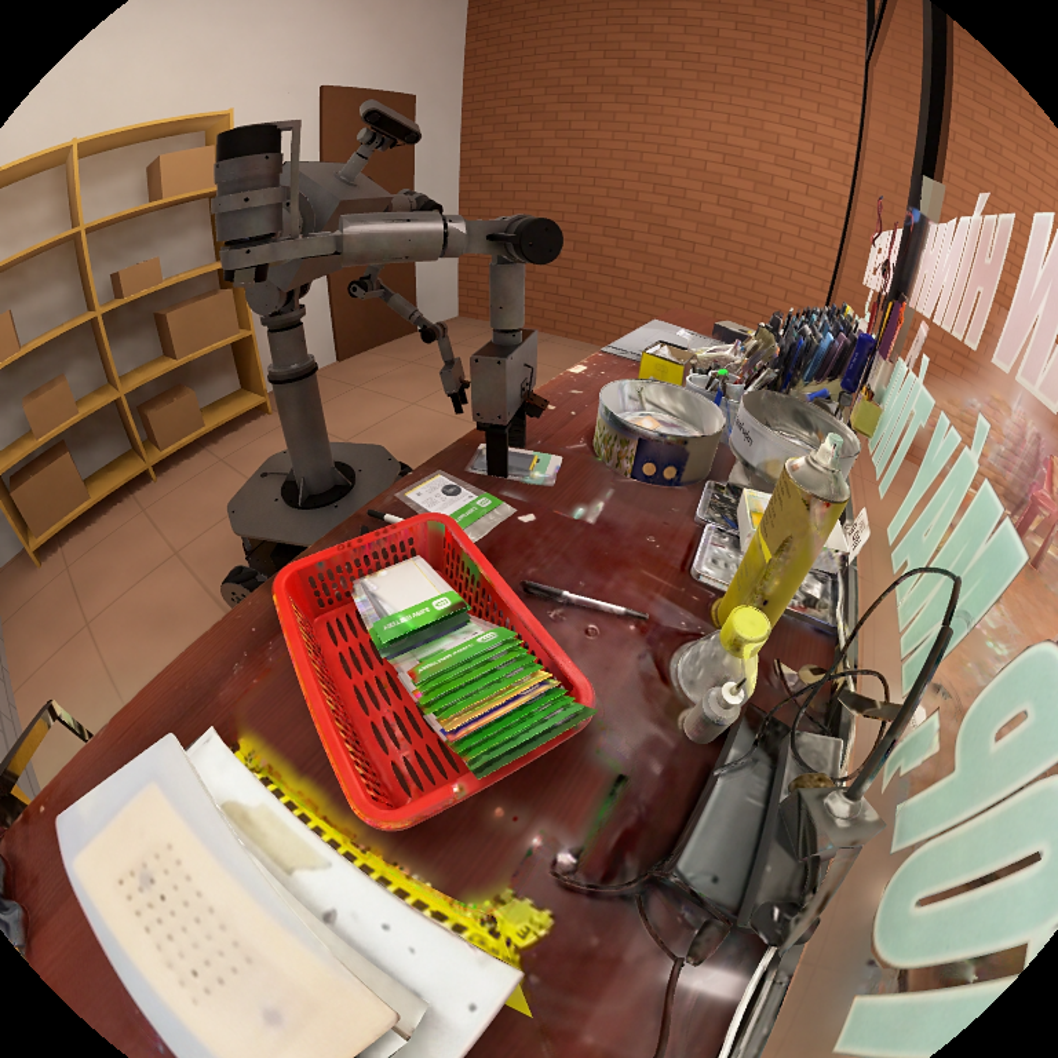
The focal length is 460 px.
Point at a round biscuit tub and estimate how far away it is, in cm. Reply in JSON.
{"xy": [633, 462], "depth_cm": 65.1}
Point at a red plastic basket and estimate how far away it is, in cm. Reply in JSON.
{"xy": [444, 794], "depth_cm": 26.4}
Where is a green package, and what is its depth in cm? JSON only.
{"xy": [455, 650], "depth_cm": 36.1}
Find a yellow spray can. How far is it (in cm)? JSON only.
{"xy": [814, 482], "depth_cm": 32.5}
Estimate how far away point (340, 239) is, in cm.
32.8
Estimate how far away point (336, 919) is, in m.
0.168
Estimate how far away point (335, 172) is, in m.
0.717
